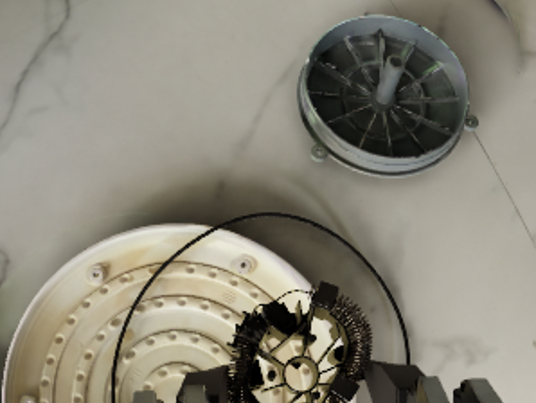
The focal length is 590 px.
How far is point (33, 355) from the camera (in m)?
0.33
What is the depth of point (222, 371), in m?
0.19
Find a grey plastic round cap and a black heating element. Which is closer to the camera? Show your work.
Grey plastic round cap: at (371, 103), depth: about 36.6 cm
Black heating element: at (241, 387), depth: about 21.2 cm
Compare the depths: 21.2 < 36.6
Answer: black heating element
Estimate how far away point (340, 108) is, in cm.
36.8
